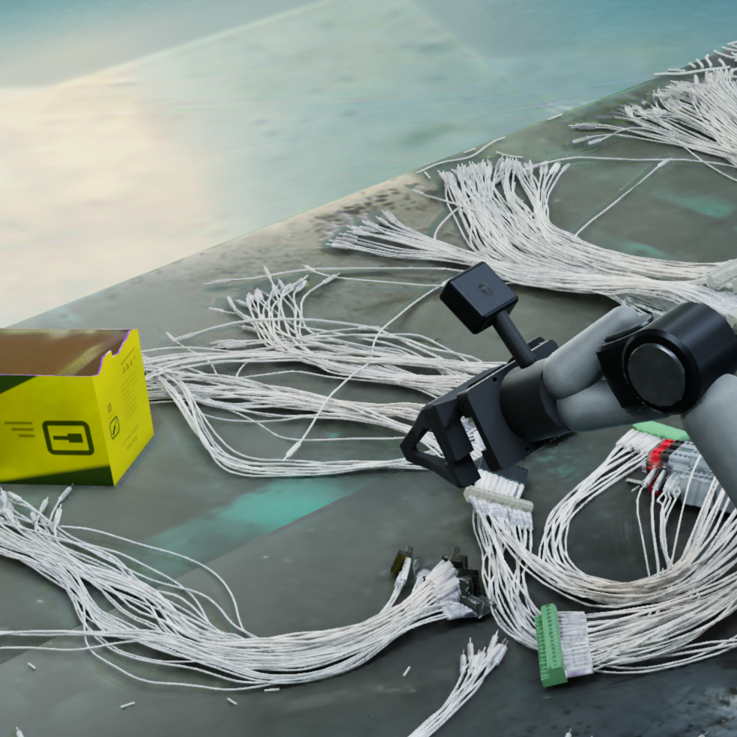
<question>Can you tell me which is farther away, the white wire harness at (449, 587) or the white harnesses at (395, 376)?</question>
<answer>The white harnesses.</answer>
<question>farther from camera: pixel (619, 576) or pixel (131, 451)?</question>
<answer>Pixel (131, 451).</answer>
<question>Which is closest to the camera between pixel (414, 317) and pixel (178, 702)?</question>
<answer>Pixel (178, 702).</answer>
